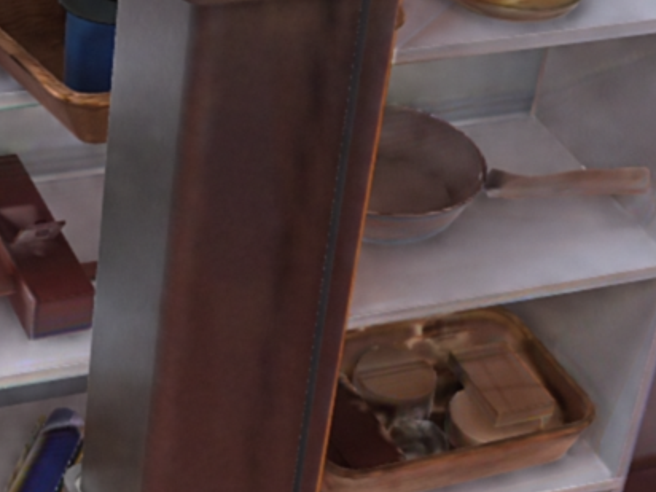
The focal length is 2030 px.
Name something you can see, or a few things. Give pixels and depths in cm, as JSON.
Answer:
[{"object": "brown wood plane", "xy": [32, 255], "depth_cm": 192.9}, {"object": "frying pan", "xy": [424, 148], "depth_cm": 223.6}]

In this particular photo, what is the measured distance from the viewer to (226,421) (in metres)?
1.214

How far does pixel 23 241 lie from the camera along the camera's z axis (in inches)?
76.28

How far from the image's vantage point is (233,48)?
3.476 feet

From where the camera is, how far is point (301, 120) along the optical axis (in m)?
1.107

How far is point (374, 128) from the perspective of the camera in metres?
1.135

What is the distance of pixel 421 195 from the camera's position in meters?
2.191

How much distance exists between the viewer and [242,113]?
108.7 cm

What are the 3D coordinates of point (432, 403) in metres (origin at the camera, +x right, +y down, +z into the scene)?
(0.120, 0.182, 2.351)

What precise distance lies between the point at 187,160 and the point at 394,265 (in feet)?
3.276

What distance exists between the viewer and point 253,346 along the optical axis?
118.8 centimetres

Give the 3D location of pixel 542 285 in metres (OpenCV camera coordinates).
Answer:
(0.218, 0.041, 2.085)
